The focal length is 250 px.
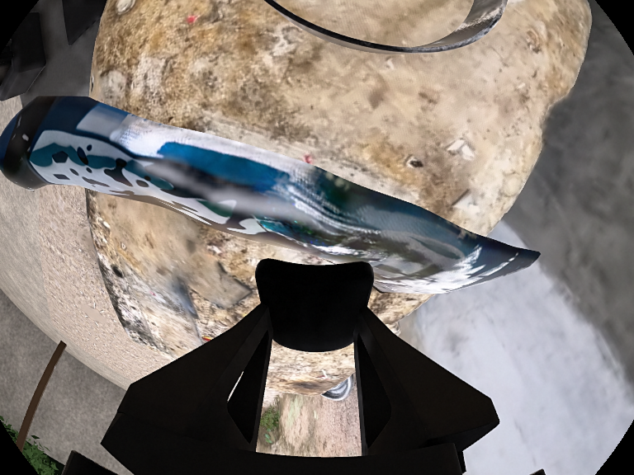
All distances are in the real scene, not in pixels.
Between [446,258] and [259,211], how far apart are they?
116mm

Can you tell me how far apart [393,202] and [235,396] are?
0.395 ft

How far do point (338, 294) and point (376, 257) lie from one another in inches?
2.86

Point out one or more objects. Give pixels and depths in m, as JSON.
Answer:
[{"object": "curved camouflage shell", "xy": [47, 143], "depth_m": 0.099}]

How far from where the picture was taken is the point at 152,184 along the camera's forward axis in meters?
0.127

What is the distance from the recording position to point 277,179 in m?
0.127

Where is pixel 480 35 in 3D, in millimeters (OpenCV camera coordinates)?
(95, -118, 91)

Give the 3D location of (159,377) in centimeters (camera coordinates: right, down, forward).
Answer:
(-3.7, 3.3, 4.4)

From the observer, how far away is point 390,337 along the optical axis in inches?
2.88

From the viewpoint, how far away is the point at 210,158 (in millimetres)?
120

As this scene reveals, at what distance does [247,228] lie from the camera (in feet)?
0.497

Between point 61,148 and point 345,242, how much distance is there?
0.692ft

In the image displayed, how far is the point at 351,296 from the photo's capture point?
0.092 meters

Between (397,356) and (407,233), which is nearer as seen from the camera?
(397,356)

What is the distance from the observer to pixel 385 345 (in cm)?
6.9

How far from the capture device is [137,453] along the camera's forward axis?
26mm

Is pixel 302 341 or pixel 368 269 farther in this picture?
pixel 302 341
